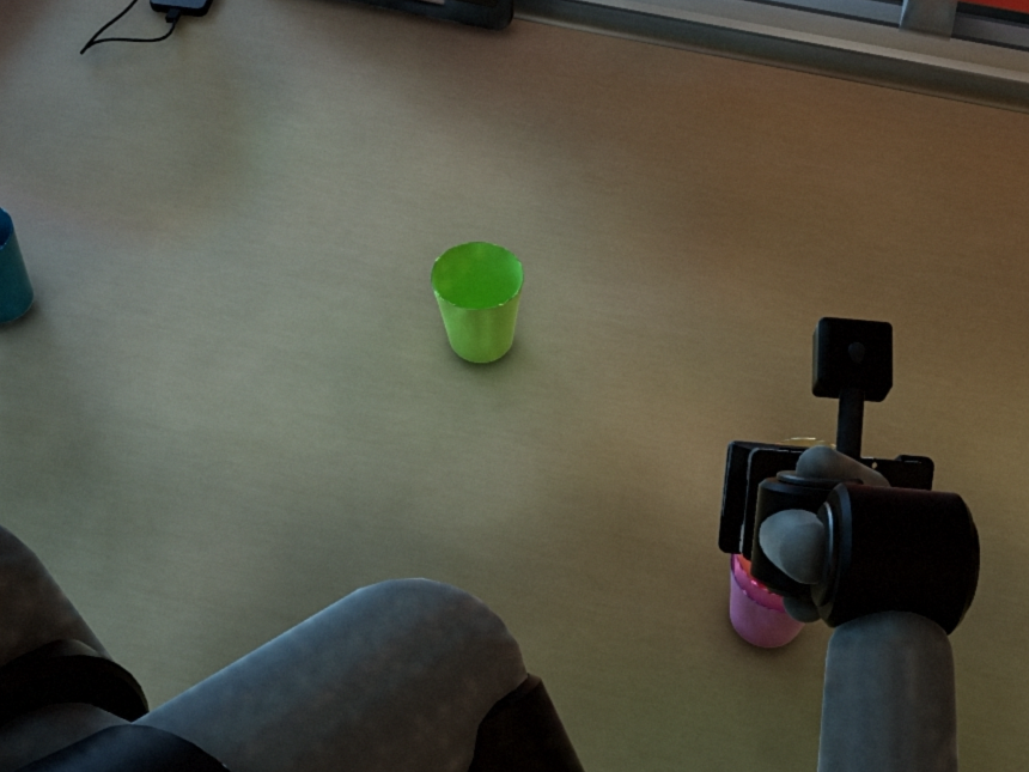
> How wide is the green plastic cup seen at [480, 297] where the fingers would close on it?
The green plastic cup seen at [480, 297] is approximately 7.1 centimetres in width.
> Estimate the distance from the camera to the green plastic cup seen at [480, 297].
The camera's distance to the green plastic cup seen at [480, 297] comes out to 102.4 centimetres.
